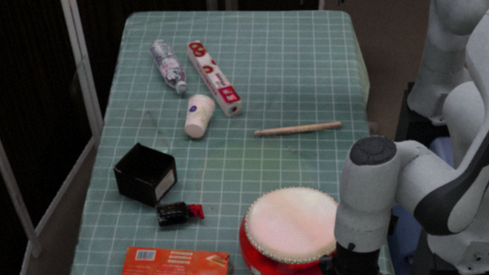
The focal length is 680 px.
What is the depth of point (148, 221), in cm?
161.8
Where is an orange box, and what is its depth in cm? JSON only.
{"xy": [140, 260], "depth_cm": 149.0}
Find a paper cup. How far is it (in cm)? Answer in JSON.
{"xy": [195, 125], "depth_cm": 177.3}
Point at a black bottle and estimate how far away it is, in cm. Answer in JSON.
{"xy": [168, 219], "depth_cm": 158.0}
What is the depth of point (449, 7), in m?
1.54
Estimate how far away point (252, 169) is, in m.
1.73
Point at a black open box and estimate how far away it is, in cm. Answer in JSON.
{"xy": [147, 168], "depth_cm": 172.6}
